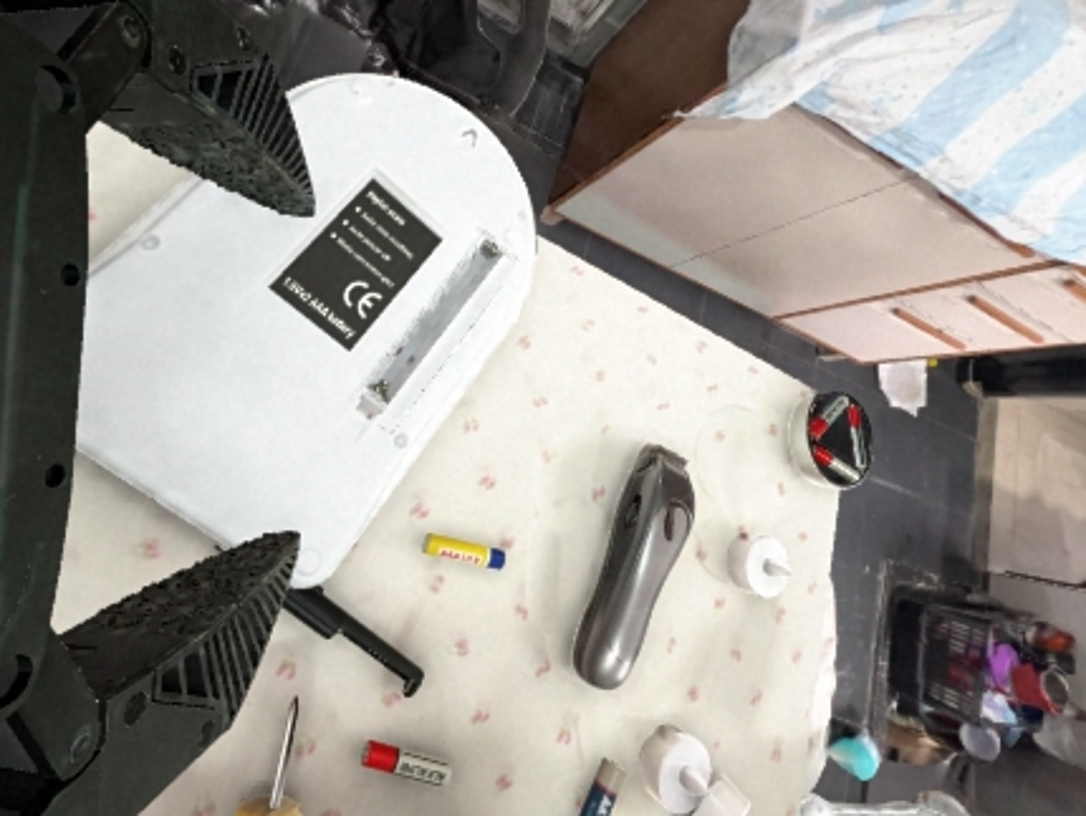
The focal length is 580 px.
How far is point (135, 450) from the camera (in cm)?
22.1
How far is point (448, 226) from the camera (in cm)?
29.0
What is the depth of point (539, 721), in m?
0.306
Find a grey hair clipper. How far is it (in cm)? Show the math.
Position in the image: (662, 514)
Edge pixels: (596, 689), (675, 452)
Span in the image = sqrt((675 - 596)**2 + (689 - 452)**2) = 250 px
Real span ~ 13.3 cm
Distance = focal length * real span / span in the image = 580 * 13.3 / 250 = 30.9 cm
